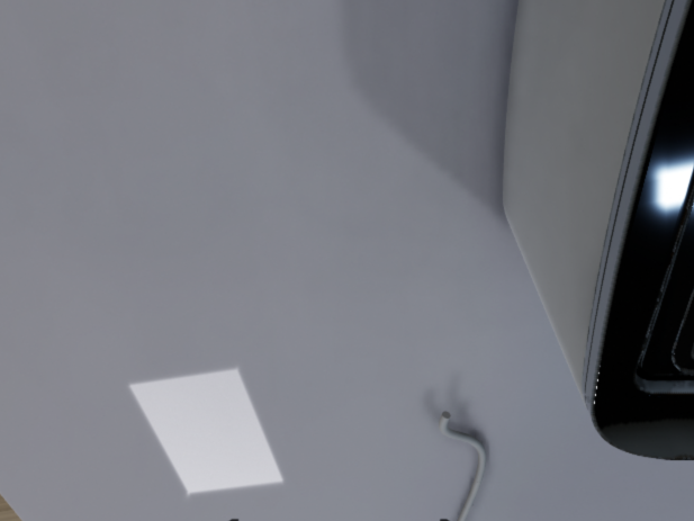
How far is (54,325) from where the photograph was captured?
454 millimetres

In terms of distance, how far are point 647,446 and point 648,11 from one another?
0.169m

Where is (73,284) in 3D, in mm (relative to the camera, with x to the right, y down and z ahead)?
(-183, 16, 434)

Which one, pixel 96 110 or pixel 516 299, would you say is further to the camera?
pixel 516 299

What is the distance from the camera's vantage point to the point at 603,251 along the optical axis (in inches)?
8.68

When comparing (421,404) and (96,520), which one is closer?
(421,404)

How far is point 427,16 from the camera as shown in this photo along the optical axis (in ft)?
1.106

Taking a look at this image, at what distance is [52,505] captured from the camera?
1.859 feet

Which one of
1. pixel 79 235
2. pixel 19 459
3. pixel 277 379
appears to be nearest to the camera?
pixel 79 235

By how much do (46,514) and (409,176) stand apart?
17.90 inches

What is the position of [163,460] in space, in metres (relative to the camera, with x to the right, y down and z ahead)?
(-0.152, 0.166, 0.531)

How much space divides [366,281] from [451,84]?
0.459ft

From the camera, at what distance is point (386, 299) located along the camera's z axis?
43.7cm

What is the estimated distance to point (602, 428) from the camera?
24.9cm

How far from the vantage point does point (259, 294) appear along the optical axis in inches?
17.18

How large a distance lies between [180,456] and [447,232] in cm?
29.5

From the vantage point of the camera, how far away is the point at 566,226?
25.8 centimetres

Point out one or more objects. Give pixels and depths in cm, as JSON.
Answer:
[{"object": "power cord", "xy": [450, 432], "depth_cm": 48.3}]
